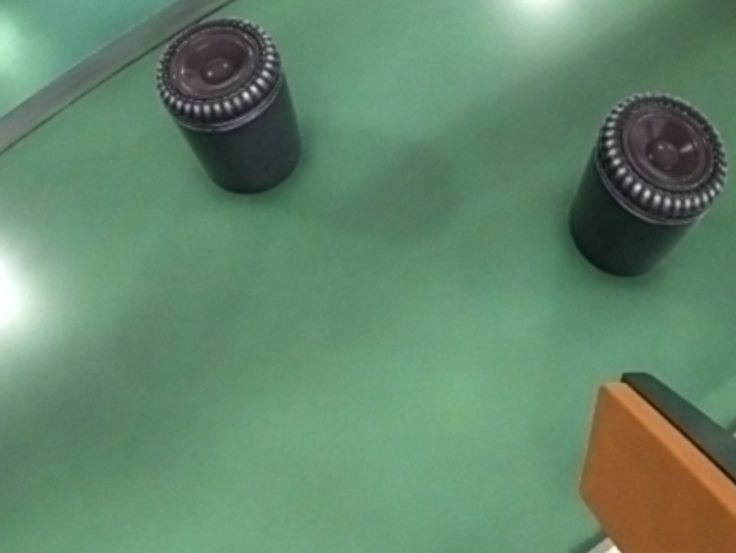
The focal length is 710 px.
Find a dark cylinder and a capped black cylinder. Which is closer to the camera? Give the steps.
Dark cylinder: at (199, 80), depth ≈ 32.1 cm
Capped black cylinder: at (619, 196), depth ≈ 27.2 cm
Comparison: 27.2 < 32.1
Answer: capped black cylinder
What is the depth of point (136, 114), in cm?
42.2
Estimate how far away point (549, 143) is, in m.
0.366
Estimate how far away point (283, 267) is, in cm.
37.6
